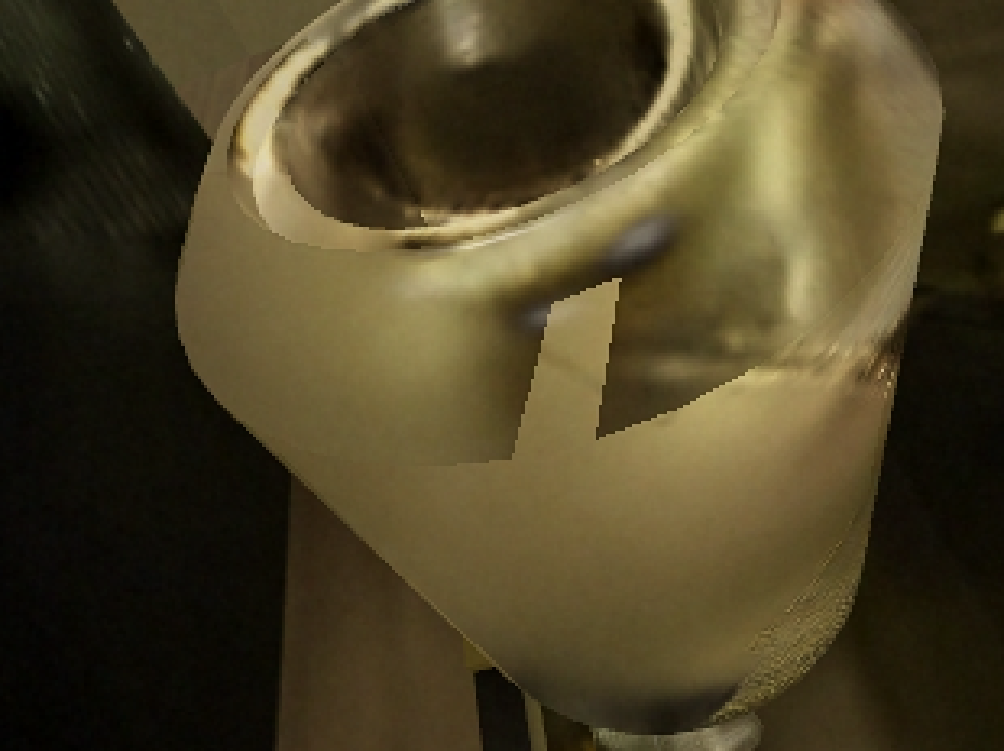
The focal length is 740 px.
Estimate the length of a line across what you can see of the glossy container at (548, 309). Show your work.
True size ~ 12.9 cm
Opposite edges: (188, 231), (899, 361)
Size in the image = sqrt((899 - 188)**2 + (361 - 231)**2) = 723 px
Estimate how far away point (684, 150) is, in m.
0.10
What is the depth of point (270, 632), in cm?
28.7
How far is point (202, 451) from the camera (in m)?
0.28
